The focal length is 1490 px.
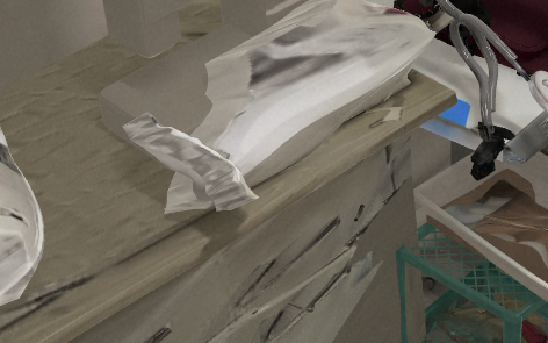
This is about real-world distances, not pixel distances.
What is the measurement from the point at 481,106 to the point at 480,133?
0.173 feet

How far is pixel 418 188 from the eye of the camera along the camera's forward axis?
275.9 centimetres

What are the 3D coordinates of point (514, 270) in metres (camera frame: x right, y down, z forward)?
(0.415, 0.170, 2.579)

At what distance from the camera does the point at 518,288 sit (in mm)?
2984

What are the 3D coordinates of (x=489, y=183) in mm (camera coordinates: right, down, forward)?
(410, 22, 2850)

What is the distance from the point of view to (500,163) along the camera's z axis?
9.407 ft

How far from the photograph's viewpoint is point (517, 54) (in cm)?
278.5

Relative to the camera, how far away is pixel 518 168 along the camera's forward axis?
2876 mm

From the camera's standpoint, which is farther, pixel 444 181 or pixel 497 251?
pixel 444 181

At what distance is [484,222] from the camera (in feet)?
8.882

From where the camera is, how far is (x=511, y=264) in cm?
258.3

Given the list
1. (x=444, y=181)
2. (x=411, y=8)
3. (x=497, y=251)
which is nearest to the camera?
(x=497, y=251)

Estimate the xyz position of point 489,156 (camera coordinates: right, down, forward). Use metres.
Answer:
(0.373, -0.026, 2.597)

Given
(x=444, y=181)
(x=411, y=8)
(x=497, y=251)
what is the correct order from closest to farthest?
(x=497, y=251) → (x=444, y=181) → (x=411, y=8)

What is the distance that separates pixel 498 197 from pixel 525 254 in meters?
0.232

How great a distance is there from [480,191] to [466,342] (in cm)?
29.8

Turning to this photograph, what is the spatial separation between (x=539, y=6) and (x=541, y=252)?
1.768ft

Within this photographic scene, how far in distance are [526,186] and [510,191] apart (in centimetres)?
3.5

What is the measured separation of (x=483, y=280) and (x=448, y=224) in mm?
387

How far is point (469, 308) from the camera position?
297.7 centimetres

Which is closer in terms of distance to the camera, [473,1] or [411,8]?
[473,1]

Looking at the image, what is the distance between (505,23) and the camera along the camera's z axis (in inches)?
111.09
